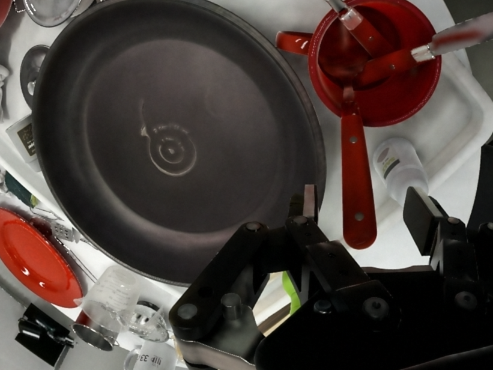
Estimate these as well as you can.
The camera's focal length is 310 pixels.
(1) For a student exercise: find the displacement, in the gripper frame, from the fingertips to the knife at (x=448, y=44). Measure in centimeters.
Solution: 5.9 centimeters right, 9.0 centimeters up, 3.6 centimeters forward
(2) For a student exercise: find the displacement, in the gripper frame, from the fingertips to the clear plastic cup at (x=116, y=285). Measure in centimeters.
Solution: 29.9 centimeters left, 21.8 centimeters down, 12.4 centimeters forward
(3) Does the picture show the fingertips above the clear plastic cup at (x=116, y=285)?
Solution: yes
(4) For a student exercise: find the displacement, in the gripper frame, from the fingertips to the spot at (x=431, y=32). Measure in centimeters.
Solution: 5.0 centimeters right, 9.8 centimeters up, 4.4 centimeters forward
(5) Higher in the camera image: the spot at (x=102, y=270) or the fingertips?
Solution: the fingertips
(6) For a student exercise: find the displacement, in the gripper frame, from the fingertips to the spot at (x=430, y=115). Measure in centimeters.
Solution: 9.1 centimeters right, 2.5 centimeters up, 13.3 centimeters forward
